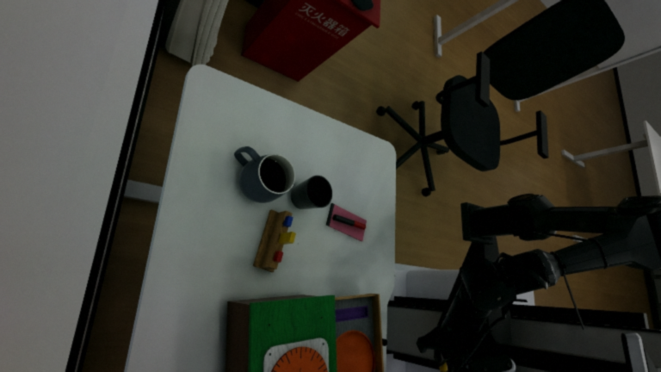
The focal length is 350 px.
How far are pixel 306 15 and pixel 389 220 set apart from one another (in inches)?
35.35

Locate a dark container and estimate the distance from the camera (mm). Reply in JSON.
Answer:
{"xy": [303, 198], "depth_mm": 740}

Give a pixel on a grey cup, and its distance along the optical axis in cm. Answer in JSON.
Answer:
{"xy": [253, 183], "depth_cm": 66.4}

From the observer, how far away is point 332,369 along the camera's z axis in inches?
25.10

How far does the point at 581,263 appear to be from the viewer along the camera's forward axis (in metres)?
0.517

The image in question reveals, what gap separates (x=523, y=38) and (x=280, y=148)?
4.758 feet

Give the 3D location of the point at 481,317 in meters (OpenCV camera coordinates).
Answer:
(0.240, 0.209, 0.564)

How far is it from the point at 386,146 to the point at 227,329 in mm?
629

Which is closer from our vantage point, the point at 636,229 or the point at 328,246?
the point at 636,229

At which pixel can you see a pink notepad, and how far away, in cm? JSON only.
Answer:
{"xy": [333, 224], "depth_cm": 83.8}

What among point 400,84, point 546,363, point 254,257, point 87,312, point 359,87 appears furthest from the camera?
point 400,84

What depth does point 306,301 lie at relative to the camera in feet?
2.073

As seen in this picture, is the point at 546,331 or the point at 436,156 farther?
the point at 436,156

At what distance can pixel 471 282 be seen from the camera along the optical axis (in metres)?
0.545

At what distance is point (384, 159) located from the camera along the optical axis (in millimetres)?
999

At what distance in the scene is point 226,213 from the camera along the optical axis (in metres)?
0.690

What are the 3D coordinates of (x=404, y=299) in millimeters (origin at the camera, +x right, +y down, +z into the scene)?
(281, 432, 1352)

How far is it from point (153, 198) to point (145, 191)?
0.121 ft

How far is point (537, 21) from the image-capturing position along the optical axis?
156.4cm

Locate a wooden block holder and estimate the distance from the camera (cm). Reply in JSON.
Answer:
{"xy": [277, 238], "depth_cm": 69.7}

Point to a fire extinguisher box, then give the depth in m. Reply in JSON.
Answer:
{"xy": [311, 23], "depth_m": 1.419}

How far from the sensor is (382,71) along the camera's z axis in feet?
7.446
